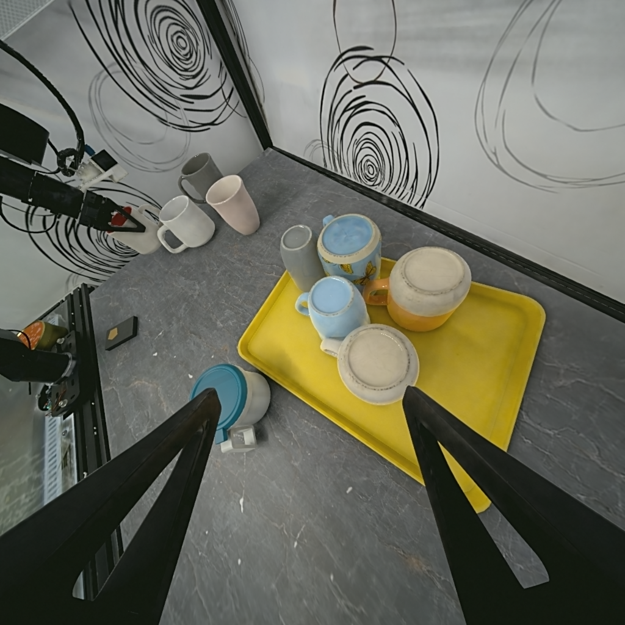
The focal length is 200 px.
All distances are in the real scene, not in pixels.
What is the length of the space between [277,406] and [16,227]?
0.55 m

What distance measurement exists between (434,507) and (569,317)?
0.34m

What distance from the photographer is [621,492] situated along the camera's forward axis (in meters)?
0.20

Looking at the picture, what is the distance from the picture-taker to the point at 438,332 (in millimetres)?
293

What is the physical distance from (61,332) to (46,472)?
12.65 inches

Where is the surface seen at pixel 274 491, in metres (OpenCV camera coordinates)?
(-0.052, 0.241, 0.275)

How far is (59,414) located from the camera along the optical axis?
0.41 m

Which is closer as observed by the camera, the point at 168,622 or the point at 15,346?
the point at 168,622

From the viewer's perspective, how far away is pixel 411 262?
0.811 feet

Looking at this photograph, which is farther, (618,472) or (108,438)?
(108,438)

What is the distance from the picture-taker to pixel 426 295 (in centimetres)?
22.5

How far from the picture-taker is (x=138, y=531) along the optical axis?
0.226ft

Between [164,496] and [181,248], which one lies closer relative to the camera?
[164,496]

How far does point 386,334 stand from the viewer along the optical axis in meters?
0.22

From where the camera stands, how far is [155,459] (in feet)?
0.20

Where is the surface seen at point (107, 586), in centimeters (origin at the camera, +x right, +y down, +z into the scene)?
(-6.2, 8.3, 6.2)

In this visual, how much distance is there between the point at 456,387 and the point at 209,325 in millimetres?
439
